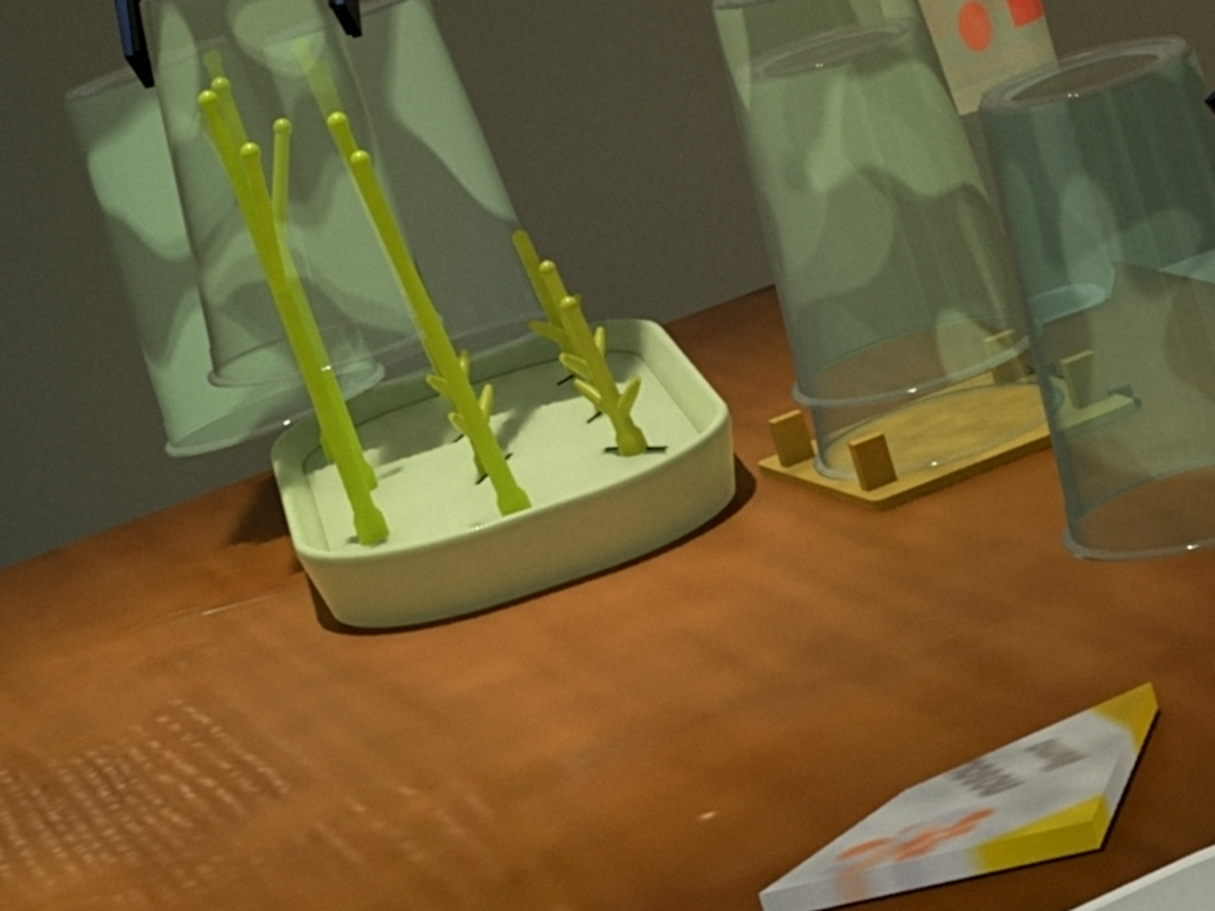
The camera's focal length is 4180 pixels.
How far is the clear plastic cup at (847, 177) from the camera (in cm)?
150.6
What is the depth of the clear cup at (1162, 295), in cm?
135.0
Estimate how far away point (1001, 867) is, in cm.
110.0
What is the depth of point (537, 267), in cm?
170.8
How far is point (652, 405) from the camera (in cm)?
163.3
